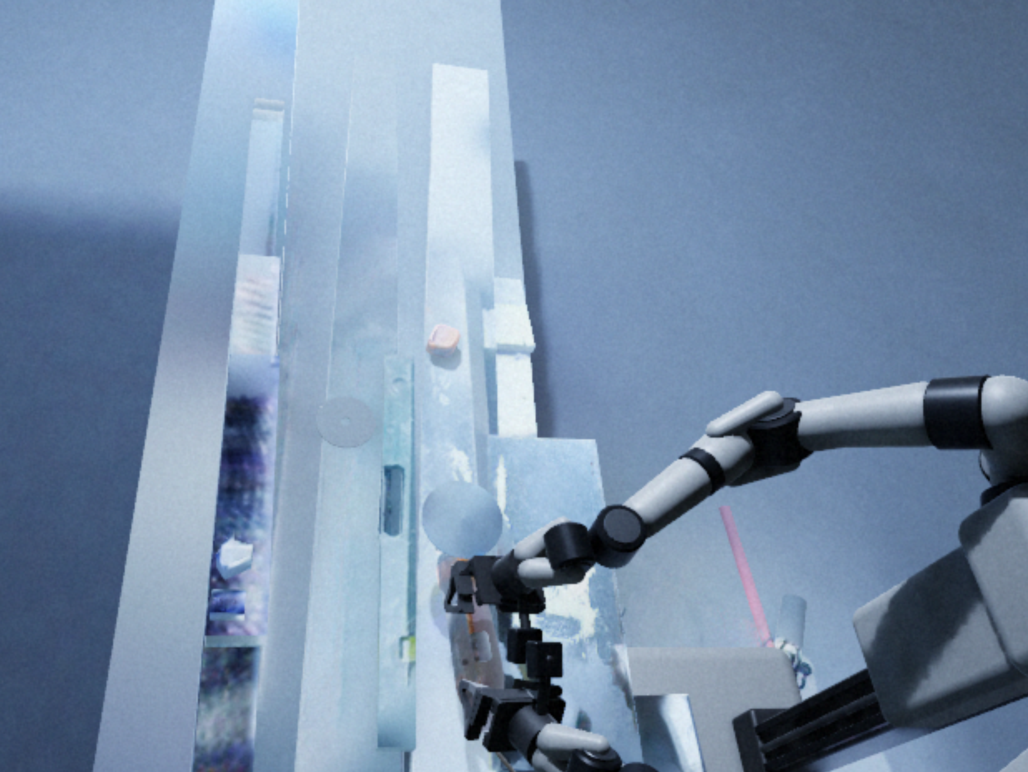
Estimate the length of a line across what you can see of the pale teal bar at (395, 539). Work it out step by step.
Actual size ≈ 61.5 cm
Edge pixels: (395, 354), (395, 752)
Size in the image = 752 - 354 = 398 px
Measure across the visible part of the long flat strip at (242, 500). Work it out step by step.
Actual size ≈ 5.4 cm
Edge pixels: (216, 499), (272, 502)
Size in the image = sqrt((272 - 216)^2 + (502 - 499)^2) = 56 px
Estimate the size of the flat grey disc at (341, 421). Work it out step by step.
Actual size ≈ 9.5 cm
Edge pixels: (316, 421), (375, 421)
Size in the image = 375 - 316 = 59 px
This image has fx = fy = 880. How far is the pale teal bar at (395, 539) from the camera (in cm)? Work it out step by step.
Distance from the camera = focal length * actual size / size in the image = 880 * 61.5 / 398 = 136.0 cm
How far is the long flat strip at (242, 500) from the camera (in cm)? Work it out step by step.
Distance from the camera = focal length * actual size / size in the image = 880 * 5.4 / 56 = 84.9 cm
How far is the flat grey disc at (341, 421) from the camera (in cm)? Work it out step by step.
Distance from the camera = focal length * actual size / size in the image = 880 * 9.5 / 59 = 141.7 cm
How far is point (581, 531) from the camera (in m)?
1.09
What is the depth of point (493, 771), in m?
1.14
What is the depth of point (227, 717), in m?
0.76
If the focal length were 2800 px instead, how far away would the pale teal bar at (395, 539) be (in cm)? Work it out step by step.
Distance from the camera = focal length * actual size / size in the image = 2800 * 61.5 / 398 = 432.7 cm
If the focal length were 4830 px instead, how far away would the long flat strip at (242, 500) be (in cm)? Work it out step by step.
Distance from the camera = focal length * actual size / size in the image = 4830 * 5.4 / 56 = 465.8 cm
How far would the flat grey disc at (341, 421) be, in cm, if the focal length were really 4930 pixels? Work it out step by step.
Distance from the camera = focal length * actual size / size in the image = 4930 * 9.5 / 59 = 793.8 cm
